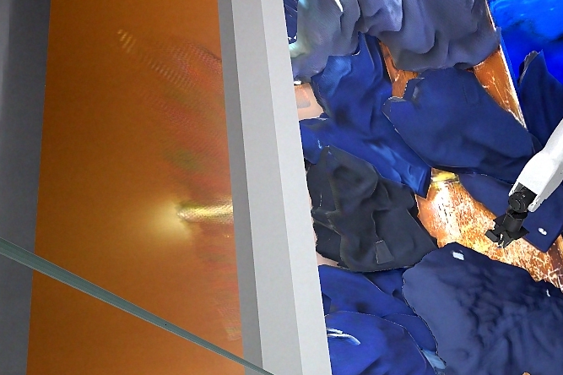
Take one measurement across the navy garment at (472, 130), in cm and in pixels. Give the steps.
Real size ≈ 37.6 cm
Edges: (433, 168), (499, 105)
Size in pixels = √((499 - 433)² + (168 - 105)²) = 91 px
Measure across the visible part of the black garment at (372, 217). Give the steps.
Real size ≈ 43.5 cm
Edges: (365, 161), (379, 270)
Size in pixels = √((379 - 365)² + (270 - 161)²) = 110 px
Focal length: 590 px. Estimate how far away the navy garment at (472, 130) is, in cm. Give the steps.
Distance from the camera = focal length · real size / size in pixels = 590 · 37.6 / 91 = 243.8 cm
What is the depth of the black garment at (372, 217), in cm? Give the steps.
Distance from the camera = focal length · real size / size in pixels = 590 · 43.5 / 110 = 233.3 cm
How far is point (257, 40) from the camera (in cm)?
115.6
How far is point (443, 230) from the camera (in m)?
2.245
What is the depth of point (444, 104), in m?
2.364
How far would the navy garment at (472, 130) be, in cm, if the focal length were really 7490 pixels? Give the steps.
Distance from the camera = focal length · real size / size in pixels = 7490 · 37.6 / 91 = 3094.8 cm
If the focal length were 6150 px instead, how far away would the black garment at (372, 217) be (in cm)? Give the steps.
Distance from the camera = focal length · real size / size in pixels = 6150 · 43.5 / 110 = 2432.0 cm
